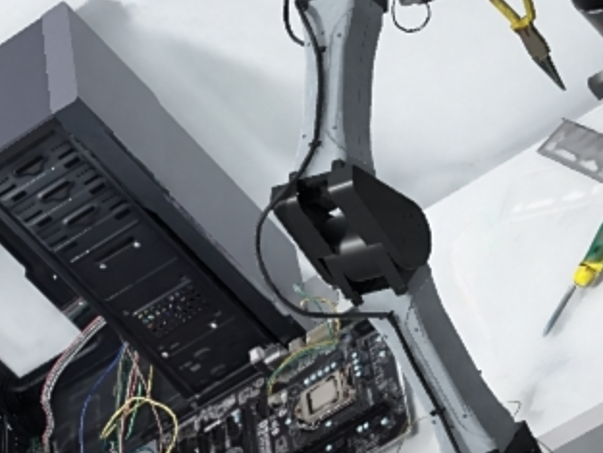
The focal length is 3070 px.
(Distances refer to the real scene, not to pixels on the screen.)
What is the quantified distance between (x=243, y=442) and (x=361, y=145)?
627mm

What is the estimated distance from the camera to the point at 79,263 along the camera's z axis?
3.244 m

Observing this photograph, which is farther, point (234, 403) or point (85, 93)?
point (234, 403)

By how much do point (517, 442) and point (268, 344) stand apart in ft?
1.856

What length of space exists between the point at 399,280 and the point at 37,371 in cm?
90.6

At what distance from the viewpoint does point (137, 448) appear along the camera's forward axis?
339.9cm

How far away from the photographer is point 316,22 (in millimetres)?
2774

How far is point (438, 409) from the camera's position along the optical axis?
2789 mm

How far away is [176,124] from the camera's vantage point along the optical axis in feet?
10.940

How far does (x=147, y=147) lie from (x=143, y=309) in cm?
19.2

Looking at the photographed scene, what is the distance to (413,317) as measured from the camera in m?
2.752

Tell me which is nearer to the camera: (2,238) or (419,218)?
(419,218)

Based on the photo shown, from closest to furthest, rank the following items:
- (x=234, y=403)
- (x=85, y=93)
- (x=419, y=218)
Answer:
(x=419, y=218)
(x=85, y=93)
(x=234, y=403)

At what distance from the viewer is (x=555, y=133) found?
331.1cm

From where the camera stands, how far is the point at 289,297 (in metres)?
3.341

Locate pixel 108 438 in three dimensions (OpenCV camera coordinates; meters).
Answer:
(-0.216, 0.238, 3.442)

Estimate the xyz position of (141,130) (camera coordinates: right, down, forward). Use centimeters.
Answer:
(-16.8, -10.1, 321.7)
